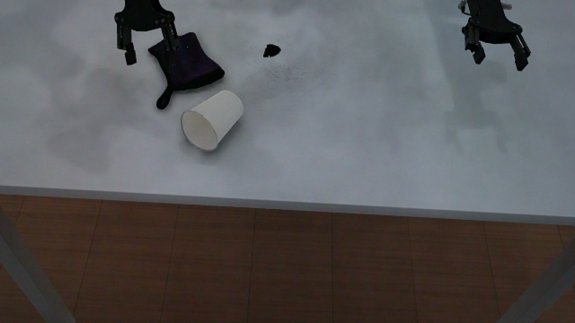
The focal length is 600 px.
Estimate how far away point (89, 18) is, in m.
1.10
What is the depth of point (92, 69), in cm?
102.3
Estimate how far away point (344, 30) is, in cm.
111.1
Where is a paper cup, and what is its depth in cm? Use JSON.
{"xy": [207, 117], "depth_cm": 88.8}
